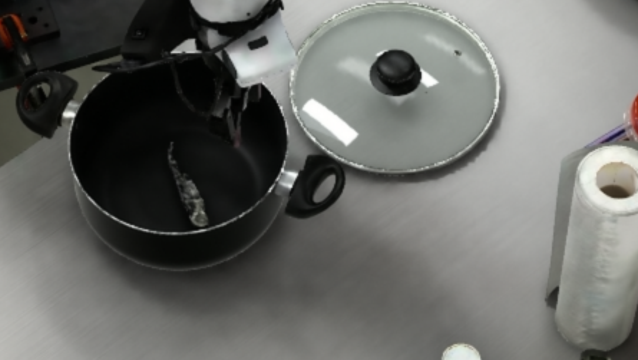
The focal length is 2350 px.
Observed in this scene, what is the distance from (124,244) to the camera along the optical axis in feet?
8.401

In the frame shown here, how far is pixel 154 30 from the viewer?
2393 millimetres

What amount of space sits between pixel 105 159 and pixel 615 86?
1.969 ft

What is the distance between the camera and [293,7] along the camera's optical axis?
281.2 centimetres

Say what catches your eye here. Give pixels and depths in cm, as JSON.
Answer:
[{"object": "glass lid", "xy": [442, 102], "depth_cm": 270.1}, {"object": "white paper towel roll", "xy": [605, 296], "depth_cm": 245.4}]

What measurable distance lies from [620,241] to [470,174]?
350 millimetres

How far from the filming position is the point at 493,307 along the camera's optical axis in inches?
101.77

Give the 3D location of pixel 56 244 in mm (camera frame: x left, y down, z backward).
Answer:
(294, 72, -2629)

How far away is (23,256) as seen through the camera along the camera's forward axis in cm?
262.1

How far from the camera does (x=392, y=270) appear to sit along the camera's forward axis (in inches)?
102.80

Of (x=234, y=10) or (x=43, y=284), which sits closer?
(x=234, y=10)

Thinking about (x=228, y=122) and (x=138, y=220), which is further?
(x=138, y=220)

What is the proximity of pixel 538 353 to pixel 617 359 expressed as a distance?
85mm

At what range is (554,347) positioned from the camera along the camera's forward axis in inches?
100.69

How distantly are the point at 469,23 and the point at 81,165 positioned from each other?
0.501 m

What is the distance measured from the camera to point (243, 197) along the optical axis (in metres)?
2.661

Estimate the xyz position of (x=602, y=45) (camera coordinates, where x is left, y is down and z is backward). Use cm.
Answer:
(-33.5, -15.9, -278.2)

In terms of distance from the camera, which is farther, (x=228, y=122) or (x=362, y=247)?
(x=362, y=247)
